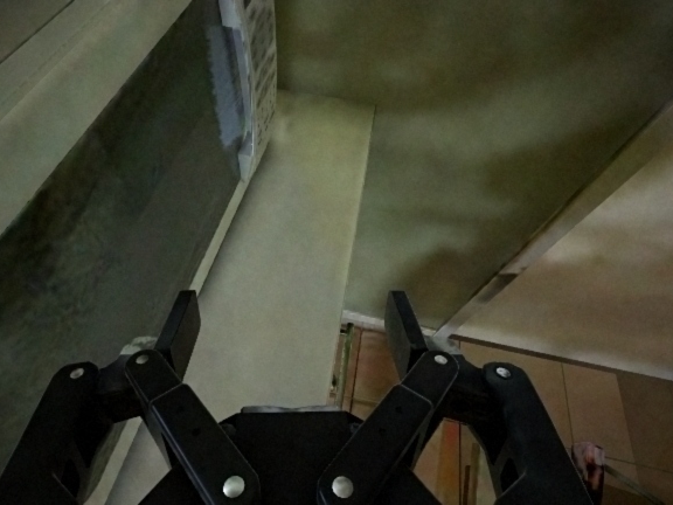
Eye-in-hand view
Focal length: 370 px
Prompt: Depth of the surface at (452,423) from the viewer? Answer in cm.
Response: 127.7 cm

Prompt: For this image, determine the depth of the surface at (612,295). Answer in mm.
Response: 1042 mm

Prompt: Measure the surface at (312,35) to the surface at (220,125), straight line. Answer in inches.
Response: 11.6 in

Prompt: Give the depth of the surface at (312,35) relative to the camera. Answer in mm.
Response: 550 mm

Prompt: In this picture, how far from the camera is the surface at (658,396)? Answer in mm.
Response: 1410 mm

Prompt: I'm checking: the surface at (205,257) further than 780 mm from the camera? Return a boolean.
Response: False

